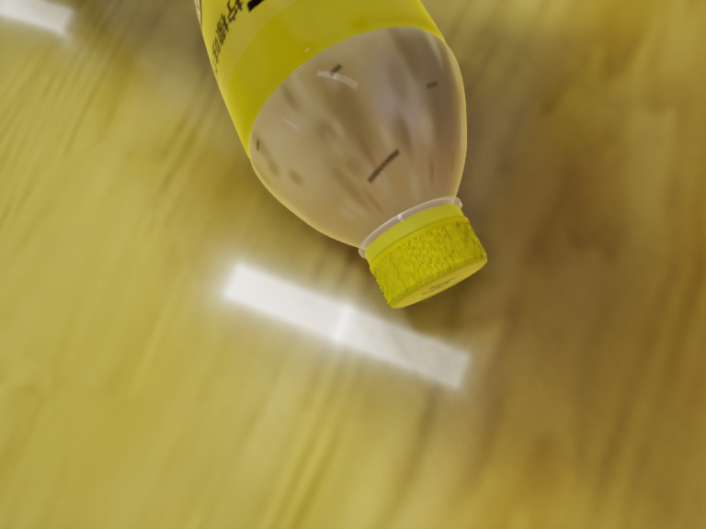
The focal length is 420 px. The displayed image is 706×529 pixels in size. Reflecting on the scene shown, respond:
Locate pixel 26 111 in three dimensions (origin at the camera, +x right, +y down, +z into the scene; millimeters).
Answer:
(-144, -68, 187)

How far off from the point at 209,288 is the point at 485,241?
0.104 meters

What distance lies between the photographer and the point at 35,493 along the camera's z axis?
150mm

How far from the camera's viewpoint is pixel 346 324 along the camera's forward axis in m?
0.152

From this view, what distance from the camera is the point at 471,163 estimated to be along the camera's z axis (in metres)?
0.161

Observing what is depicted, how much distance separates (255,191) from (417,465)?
11.6 cm

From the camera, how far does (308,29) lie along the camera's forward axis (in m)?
0.100

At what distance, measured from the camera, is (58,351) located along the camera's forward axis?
16.1 cm

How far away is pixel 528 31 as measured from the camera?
0.561ft

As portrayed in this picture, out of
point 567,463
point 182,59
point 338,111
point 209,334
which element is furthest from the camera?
point 182,59

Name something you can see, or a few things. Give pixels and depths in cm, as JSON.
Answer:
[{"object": "yellow bottle cap", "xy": [421, 265], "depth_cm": 10.5}, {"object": "drink bottle", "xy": [369, 132], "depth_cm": 10.0}]

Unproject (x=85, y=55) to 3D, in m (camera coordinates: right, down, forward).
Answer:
(-0.120, -0.094, 0.191)

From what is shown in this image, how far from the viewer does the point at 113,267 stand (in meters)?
0.166

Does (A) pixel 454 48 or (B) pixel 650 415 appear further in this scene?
(A) pixel 454 48

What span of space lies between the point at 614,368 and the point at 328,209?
0.109 m

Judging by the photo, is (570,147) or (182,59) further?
(182,59)

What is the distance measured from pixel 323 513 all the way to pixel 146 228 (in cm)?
12.4

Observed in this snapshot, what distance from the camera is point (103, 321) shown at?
6.36 inches
